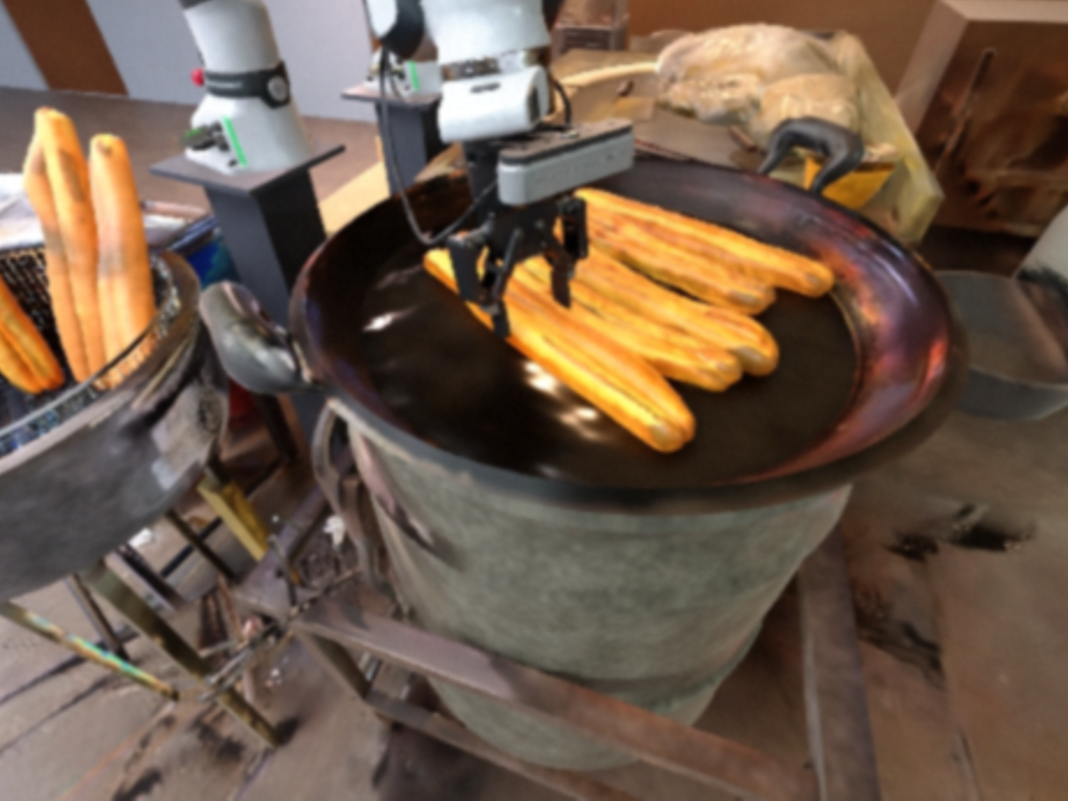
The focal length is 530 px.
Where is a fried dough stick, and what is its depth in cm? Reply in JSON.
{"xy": [668, 424], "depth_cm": 41.2}
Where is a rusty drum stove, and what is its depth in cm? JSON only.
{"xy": [633, 635], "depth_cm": 47.2}
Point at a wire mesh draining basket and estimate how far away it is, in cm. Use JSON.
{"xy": [12, 399], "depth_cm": 74.7}
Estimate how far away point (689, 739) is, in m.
0.48
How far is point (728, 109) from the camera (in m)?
1.15
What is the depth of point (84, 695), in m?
1.07
